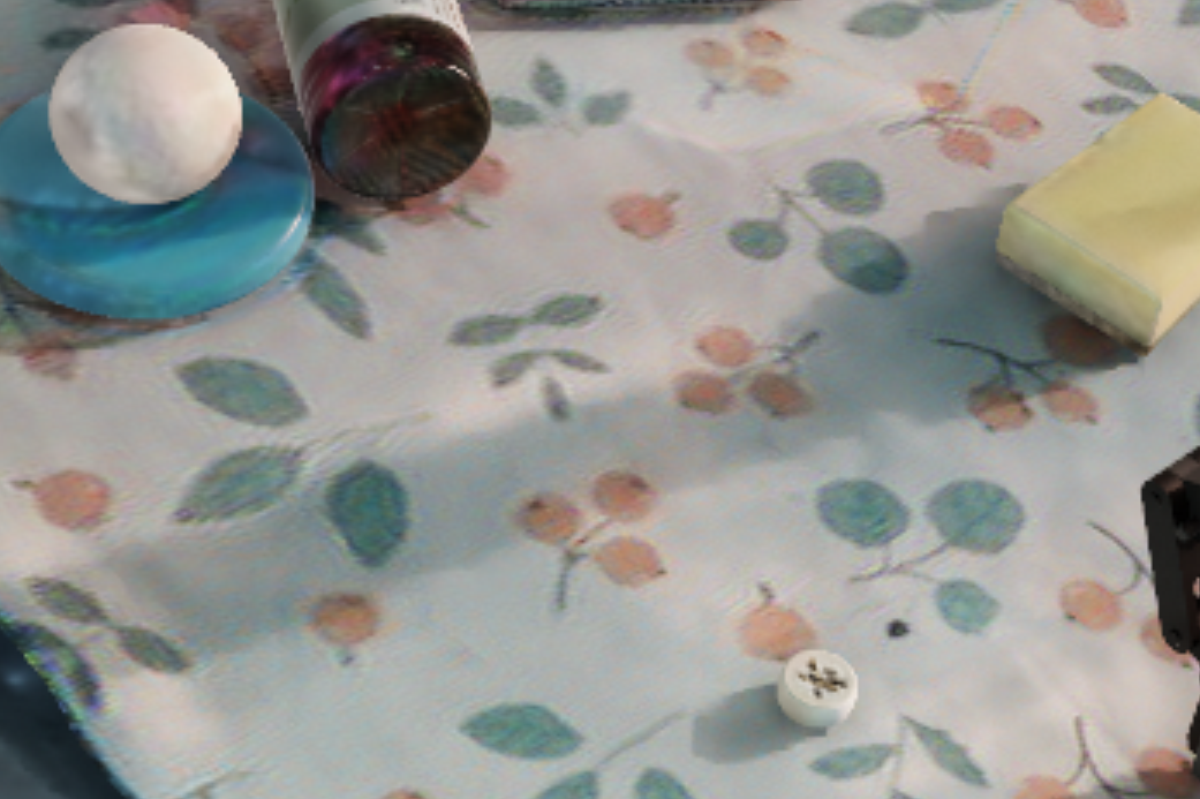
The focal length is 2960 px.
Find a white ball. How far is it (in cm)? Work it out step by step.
Position in the image: (129, 91)
Endpoints: (48, 114), (241, 114)
Span in pixels = 241 - 48 = 193 px
Actual span ≈ 6.3 cm
Distance = focal length · actual span / span in pixels = 2960 · 6.3 / 193 = 96.6 cm
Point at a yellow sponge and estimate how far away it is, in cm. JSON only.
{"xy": [1125, 205], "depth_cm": 107.2}
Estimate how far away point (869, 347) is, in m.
1.043
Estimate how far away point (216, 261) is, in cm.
100.4
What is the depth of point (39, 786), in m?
0.858
